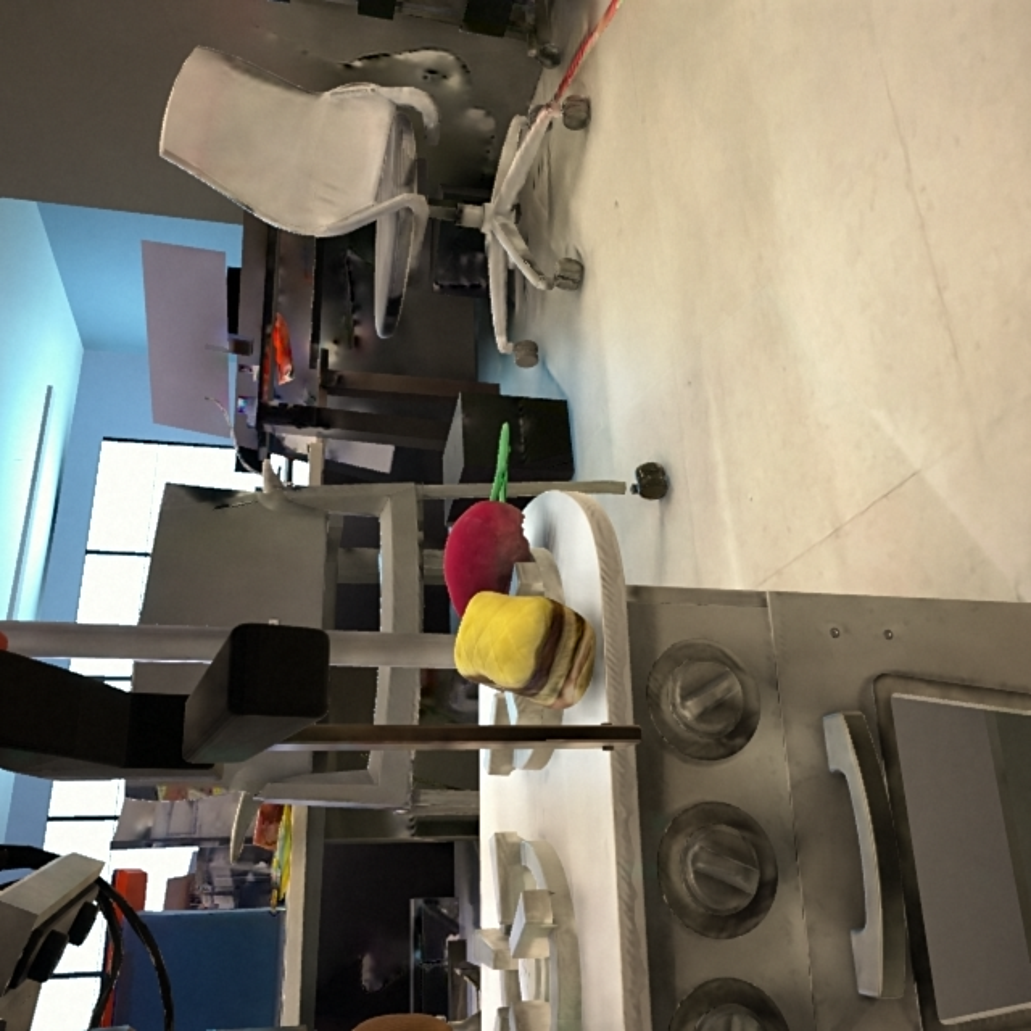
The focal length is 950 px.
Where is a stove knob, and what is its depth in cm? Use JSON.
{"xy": [716, 878], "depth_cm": 42.7}
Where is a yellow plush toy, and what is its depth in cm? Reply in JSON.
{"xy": [509, 638], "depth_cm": 45.0}
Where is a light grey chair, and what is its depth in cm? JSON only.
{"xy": [353, 194], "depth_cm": 209.9}
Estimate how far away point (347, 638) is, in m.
0.682
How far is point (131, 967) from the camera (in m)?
1.574
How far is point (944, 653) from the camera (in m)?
0.501
